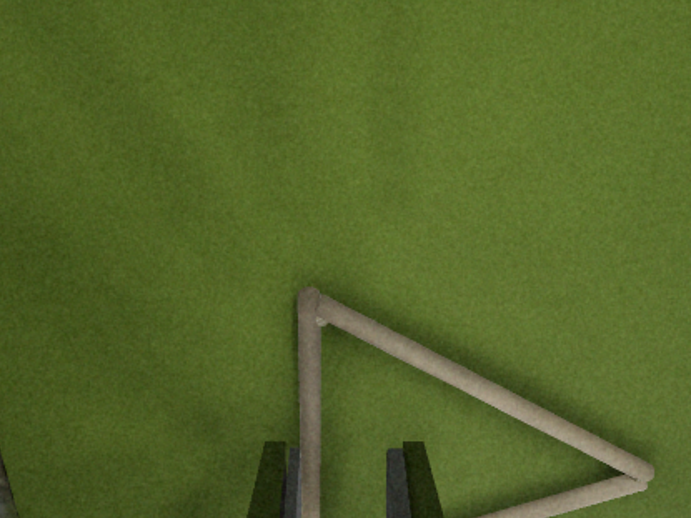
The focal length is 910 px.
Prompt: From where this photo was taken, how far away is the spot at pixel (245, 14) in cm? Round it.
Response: 15 cm

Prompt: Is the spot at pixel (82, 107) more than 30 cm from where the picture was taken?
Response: no

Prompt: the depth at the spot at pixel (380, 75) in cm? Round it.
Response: 16 cm

